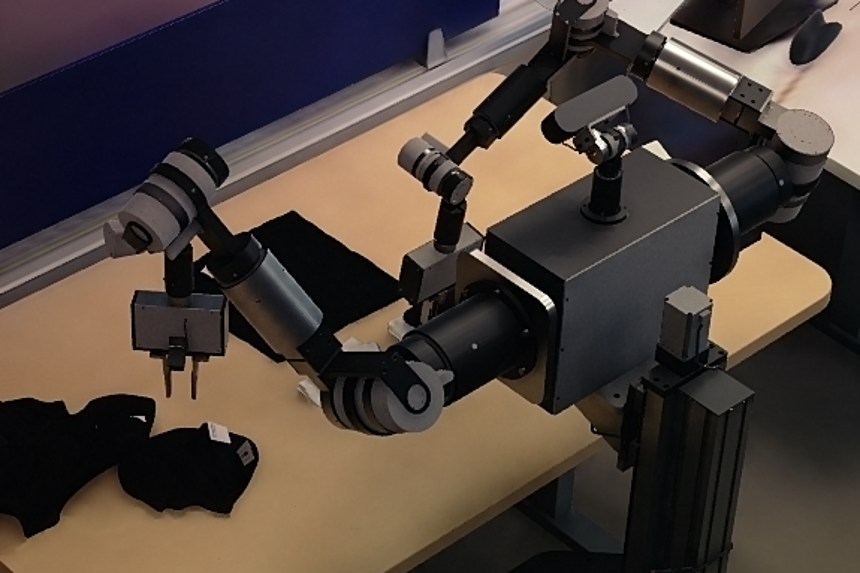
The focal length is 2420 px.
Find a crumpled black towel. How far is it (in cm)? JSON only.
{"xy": [196, 457], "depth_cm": 379.2}
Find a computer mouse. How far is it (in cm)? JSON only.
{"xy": [814, 32], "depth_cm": 472.4}
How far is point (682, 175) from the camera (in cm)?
362.1
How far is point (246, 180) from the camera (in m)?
4.368
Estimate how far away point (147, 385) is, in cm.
396.2
